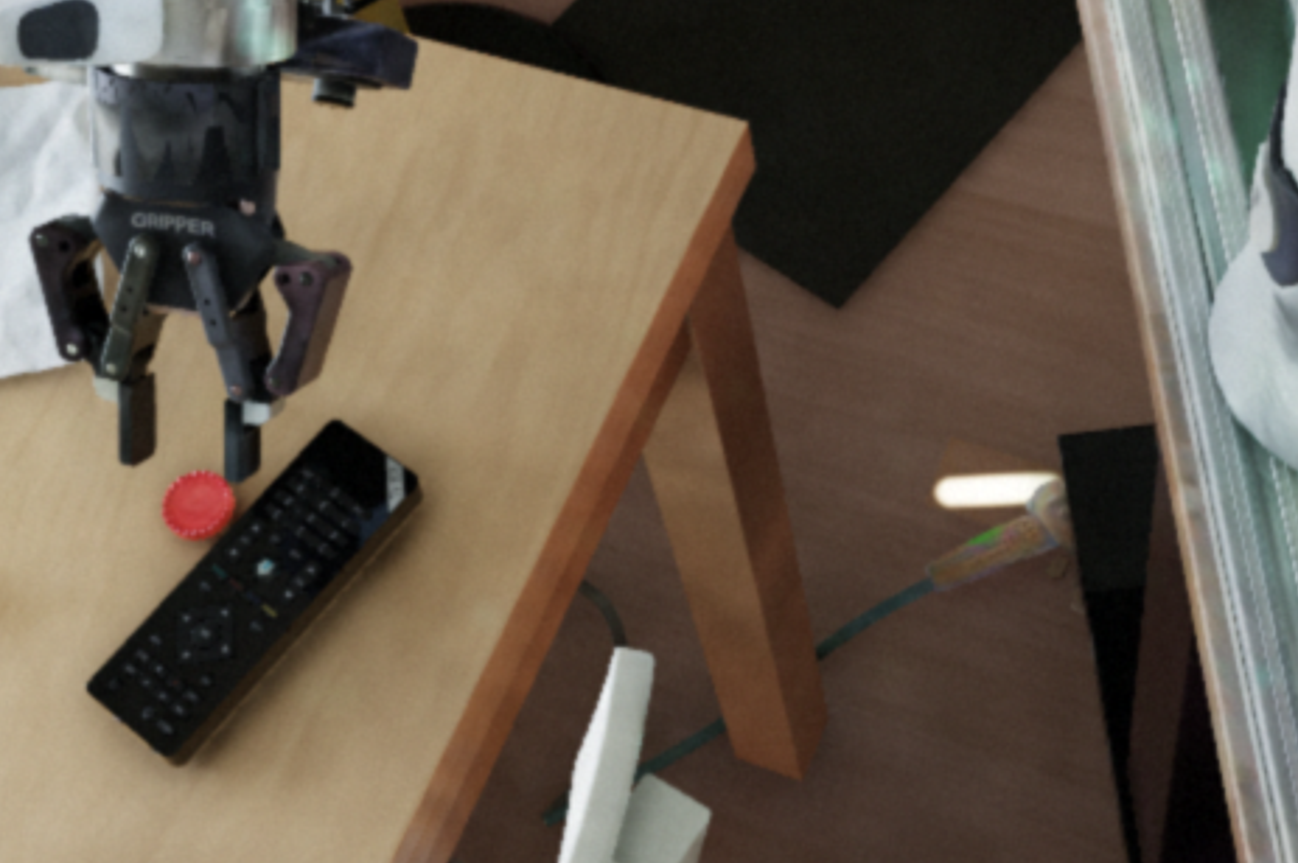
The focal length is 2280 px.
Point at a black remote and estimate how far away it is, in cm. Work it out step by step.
Position in the image: (231, 651)
Endpoints: (129, 732), (382, 451)
Span in pixels = sqrt((382 - 129)^2 + (732 - 451)^2) = 378 px
Actual span: about 16.0 cm
Distance = focal length * actual span / span in pixels = 2280 * 16.0 / 378 = 96.5 cm
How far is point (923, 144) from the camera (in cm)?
191.3
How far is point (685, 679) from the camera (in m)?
1.73
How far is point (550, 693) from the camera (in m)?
1.75
